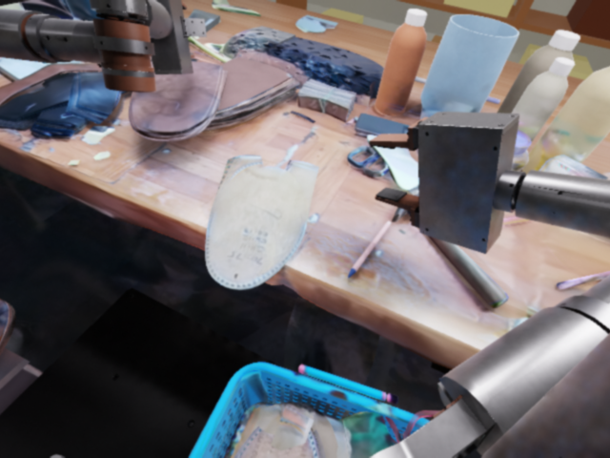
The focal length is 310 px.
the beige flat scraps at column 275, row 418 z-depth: 0.472 metres
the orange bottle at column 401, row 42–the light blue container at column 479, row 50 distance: 0.160 metres
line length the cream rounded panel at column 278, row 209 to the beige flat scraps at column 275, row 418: 0.322 metres
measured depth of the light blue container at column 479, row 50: 0.552 metres
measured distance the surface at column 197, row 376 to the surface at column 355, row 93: 0.731 metres
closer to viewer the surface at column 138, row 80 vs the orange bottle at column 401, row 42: The surface at column 138, row 80
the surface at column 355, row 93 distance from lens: 0.732 metres
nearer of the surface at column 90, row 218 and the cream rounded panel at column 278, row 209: The cream rounded panel at column 278, row 209
